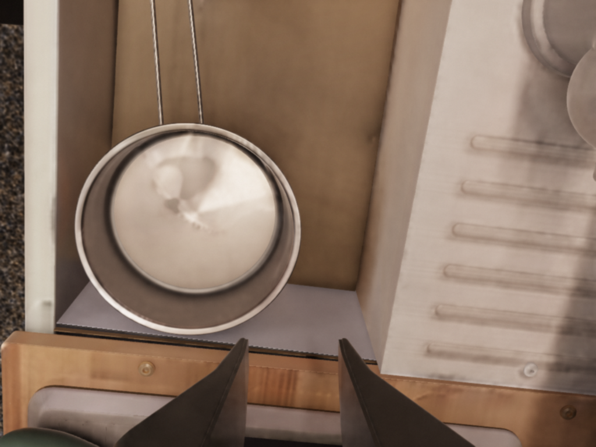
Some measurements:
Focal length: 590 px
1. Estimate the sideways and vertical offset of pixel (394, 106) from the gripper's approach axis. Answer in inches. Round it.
right by 2 inches, then up by 3 inches
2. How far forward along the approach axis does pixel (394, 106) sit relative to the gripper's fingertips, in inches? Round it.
4 inches
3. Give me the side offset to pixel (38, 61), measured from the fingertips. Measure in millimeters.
left by 99 millimeters
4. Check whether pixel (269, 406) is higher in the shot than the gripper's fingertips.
no
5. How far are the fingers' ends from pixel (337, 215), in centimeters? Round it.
15 centimeters
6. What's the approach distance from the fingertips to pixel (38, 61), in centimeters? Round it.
5 centimeters
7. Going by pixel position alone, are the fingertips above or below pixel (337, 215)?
below
